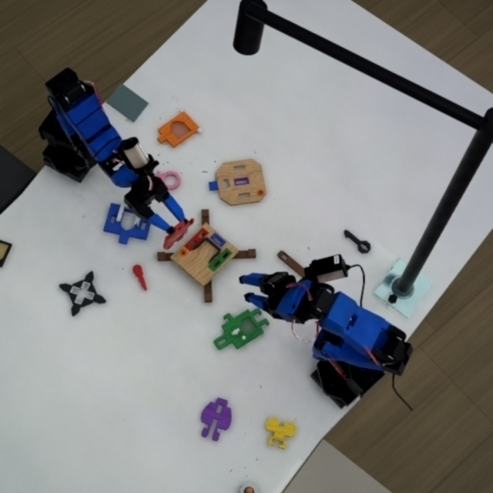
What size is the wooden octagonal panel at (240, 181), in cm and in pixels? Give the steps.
Real size ≈ 10.3 cm
Edge pixels: (208, 186), (264, 179)
Size in pixels = √((264 − 208)² + (186 − 179)²) = 56 px
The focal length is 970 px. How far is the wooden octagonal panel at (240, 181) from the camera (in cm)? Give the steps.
Distance = focal length × real size / size in pixels = 970 × 10.3 / 56 = 178.4 cm
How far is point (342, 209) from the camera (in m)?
1.784
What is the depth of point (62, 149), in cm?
177.3
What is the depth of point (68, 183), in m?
1.783
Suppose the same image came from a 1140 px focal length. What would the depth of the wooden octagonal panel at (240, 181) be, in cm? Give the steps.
Distance = focal length × real size / size in pixels = 1140 × 10.3 / 56 = 209.7 cm
